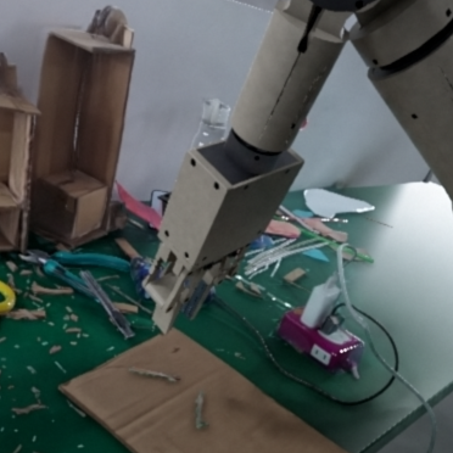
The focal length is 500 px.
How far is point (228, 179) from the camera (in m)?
0.31
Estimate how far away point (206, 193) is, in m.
0.32
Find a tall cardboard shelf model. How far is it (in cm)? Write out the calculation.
Pixel: (70, 62)
Edges: (61, 243), (95, 9)
Span in the image = sqrt((95 - 61)**2 + (243 - 9)**2) = 236 px
Actual span ~ 34.4 cm
Depth = focal length * actual span / span in the image = 500 * 34.4 / 236 = 72.9 cm
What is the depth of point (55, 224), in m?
0.82
